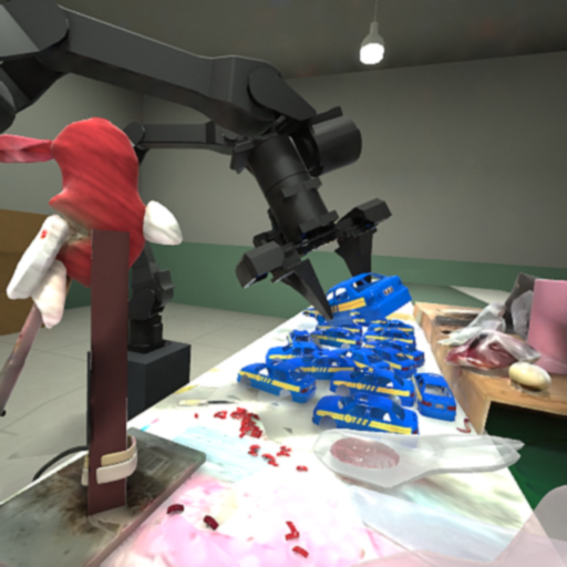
Is the tool stand seen at x=30, y=535 less than 120 mm out from the lens?
Answer: No.
Check: the spot at x=357, y=383 nearer than 300 mm to camera?
Answer: No.
From the camera's point of view, is the spot at x=183, y=449 or the spot at x=540, y=331 farther away?
Answer: The spot at x=540, y=331.
